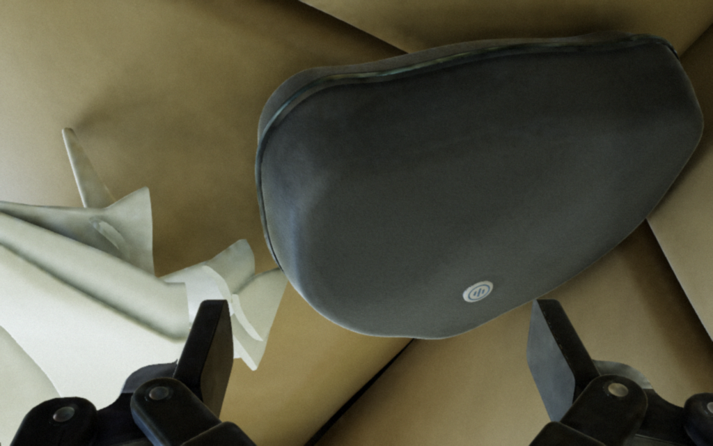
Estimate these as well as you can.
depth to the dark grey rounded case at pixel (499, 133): 32.8 centimetres
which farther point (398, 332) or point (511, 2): point (398, 332)
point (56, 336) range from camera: 34.9 centimetres
